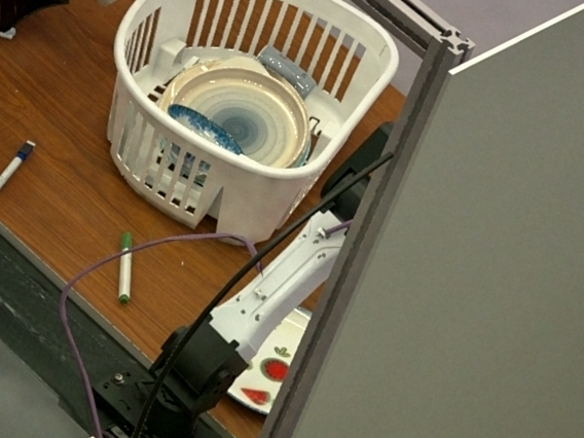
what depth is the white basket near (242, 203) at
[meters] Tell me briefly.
Depth: 3.94 meters.

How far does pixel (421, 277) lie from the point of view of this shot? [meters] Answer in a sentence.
I'd estimate 3.07 meters.

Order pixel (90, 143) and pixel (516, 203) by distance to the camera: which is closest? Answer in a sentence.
Pixel (516, 203) is nearer.

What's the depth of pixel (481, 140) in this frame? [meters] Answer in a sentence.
Pixel (481, 140) sits about 2.95 meters away.

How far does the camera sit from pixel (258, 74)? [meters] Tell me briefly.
Roughly 4.16 meters.

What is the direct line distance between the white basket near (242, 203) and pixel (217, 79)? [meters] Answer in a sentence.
They're about 0.28 meters apart.

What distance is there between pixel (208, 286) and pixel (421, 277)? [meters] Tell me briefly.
Looks like 0.90 meters.

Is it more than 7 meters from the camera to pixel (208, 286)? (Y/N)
N

